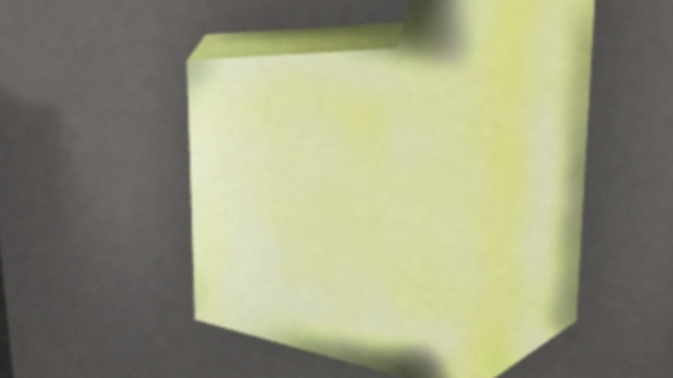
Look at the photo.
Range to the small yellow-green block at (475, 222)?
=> About 78 millimetres
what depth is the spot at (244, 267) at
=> About 82 millimetres
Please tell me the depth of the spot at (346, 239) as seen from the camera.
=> About 80 millimetres
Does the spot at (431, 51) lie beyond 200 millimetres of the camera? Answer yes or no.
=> No
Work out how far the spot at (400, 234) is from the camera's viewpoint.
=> About 79 millimetres
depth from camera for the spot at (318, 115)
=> About 77 millimetres
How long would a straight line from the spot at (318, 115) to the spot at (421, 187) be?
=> About 7 millimetres
